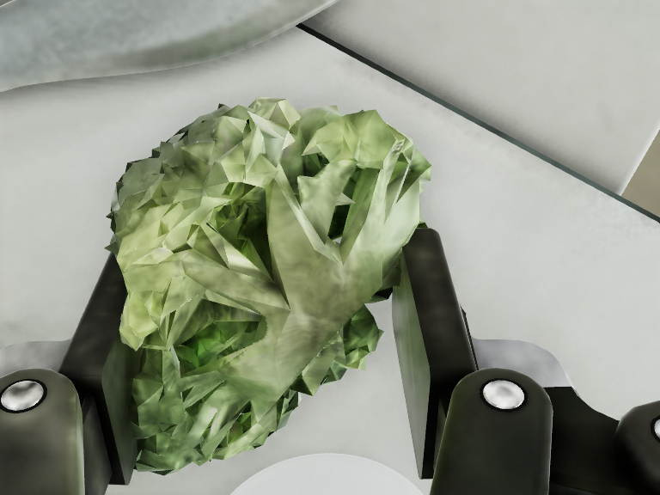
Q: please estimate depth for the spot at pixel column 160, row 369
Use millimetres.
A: 109 mm
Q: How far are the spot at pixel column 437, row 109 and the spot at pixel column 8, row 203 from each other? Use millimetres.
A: 92 mm
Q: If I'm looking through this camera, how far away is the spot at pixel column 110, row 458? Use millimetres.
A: 107 mm
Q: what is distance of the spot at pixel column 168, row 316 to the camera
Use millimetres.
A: 104 mm
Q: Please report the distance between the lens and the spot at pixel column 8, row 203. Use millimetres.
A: 160 mm
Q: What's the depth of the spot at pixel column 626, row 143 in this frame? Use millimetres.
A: 174 mm
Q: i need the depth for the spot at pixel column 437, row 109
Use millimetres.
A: 161 mm
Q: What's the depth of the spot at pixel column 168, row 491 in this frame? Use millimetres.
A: 180 mm
